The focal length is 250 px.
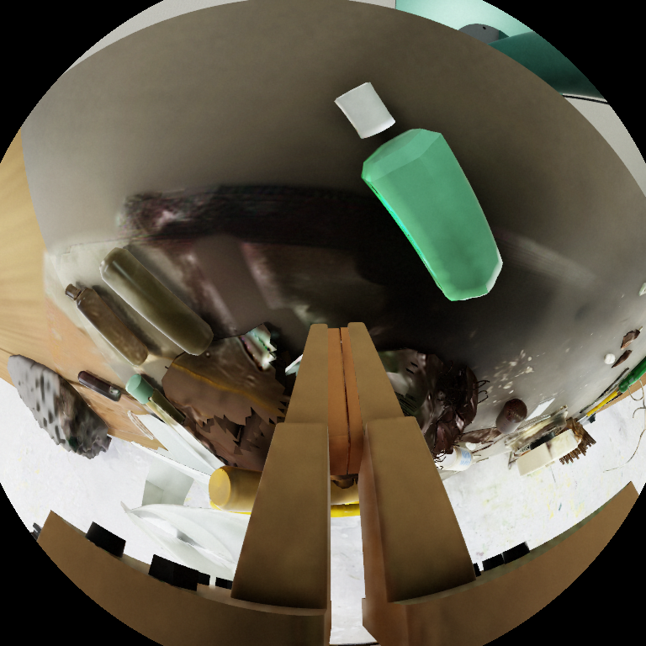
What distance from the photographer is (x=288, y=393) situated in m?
0.098

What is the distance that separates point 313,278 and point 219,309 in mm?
42

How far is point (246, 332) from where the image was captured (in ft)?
0.352

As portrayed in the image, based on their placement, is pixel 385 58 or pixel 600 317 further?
pixel 600 317

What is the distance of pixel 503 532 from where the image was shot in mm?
250

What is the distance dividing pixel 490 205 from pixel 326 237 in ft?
0.197

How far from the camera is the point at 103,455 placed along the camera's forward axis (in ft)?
0.974

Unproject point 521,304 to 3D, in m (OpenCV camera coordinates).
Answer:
(0.099, -0.009, 0.096)

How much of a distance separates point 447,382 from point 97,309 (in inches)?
7.27

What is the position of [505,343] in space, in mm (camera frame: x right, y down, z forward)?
(105, 12, 116)

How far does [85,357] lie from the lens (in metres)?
0.131

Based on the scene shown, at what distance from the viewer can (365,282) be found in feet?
0.295

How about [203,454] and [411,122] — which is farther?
[203,454]

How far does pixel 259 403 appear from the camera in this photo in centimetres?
10.8

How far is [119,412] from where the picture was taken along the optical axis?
196 mm

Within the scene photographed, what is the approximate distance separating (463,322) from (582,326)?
0.397 feet

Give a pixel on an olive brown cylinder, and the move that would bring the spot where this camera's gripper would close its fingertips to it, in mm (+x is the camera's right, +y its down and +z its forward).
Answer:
(186,335), offset (-59, -1, 22)

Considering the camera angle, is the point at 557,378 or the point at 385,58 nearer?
the point at 385,58
